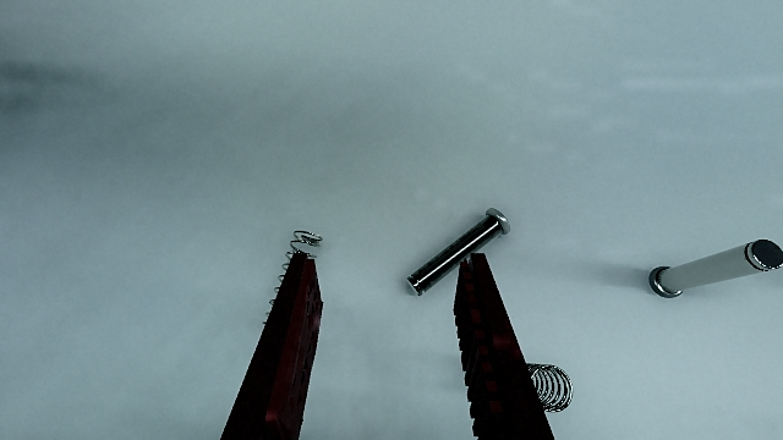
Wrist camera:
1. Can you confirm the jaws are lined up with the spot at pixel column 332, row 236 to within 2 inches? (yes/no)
no
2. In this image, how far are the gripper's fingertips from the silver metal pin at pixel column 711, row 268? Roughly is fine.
That's about 6 inches.
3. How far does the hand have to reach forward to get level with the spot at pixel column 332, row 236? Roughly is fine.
Estimated 3 inches.
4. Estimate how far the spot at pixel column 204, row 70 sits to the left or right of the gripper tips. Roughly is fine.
5 inches left, more or less.
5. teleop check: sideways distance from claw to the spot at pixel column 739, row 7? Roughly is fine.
Around 9 inches right.
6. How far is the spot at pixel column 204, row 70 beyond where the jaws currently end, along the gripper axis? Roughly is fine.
Approximately 7 inches.
